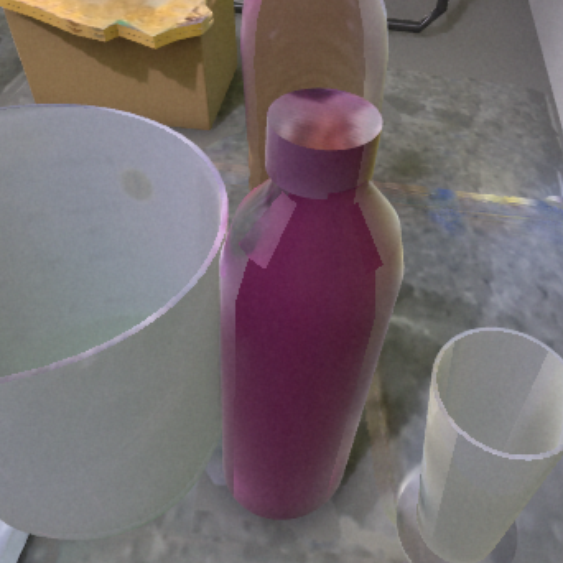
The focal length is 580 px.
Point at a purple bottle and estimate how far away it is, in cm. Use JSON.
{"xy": [338, 272], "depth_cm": 15.2}
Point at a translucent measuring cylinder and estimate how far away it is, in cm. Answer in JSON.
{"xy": [514, 382], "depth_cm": 20.8}
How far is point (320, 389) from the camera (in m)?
0.18
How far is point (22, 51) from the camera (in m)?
0.42
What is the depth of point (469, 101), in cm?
53.1
